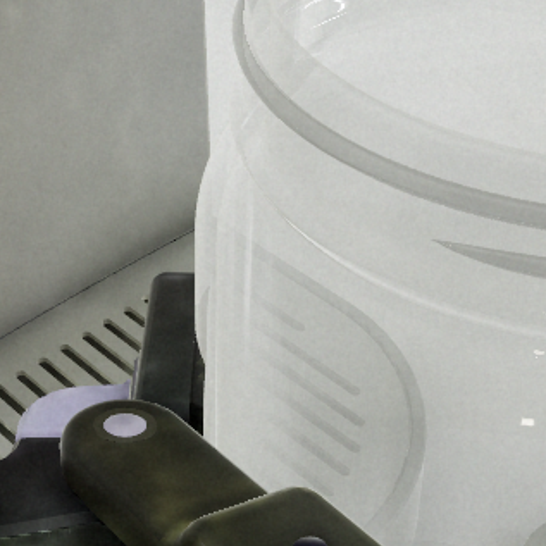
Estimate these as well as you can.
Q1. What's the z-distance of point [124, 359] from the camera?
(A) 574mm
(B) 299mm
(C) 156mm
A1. B

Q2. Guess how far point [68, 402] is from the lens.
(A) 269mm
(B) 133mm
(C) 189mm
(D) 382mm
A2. B

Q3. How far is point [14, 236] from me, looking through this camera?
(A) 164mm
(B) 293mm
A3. B

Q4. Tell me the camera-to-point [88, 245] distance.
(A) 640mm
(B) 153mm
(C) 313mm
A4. C

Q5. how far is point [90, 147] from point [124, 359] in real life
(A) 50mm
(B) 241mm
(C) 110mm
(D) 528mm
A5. A

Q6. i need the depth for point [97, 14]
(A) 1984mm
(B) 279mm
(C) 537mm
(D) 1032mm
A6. B

